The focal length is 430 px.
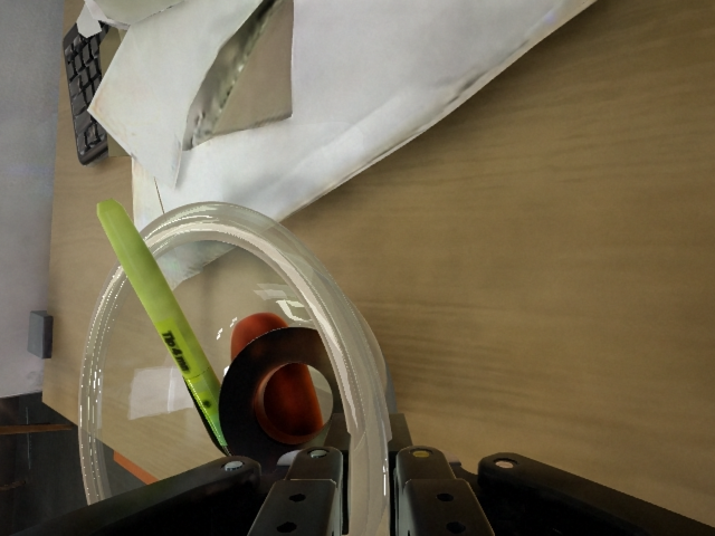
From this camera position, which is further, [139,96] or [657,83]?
[139,96]

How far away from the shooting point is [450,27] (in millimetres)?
166

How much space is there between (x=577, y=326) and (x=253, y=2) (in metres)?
0.226

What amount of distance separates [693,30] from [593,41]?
3.2 centimetres

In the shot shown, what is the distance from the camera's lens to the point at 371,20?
0.627ft

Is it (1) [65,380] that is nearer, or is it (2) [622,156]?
(2) [622,156]

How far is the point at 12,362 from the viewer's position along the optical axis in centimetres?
54.6

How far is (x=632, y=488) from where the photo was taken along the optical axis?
0.156 m

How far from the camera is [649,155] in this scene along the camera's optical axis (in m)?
0.156

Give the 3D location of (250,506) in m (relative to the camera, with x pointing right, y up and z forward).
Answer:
(-0.023, -0.051, 0.092)

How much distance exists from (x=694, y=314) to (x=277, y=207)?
19.9 centimetres

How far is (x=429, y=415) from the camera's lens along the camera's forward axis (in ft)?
0.684

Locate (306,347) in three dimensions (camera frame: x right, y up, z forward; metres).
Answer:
(-0.022, -0.035, 0.190)

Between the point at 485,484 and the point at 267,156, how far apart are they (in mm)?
207

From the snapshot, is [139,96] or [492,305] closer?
[492,305]

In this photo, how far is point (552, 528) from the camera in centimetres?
8.8

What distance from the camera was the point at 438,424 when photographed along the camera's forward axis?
0.205 metres
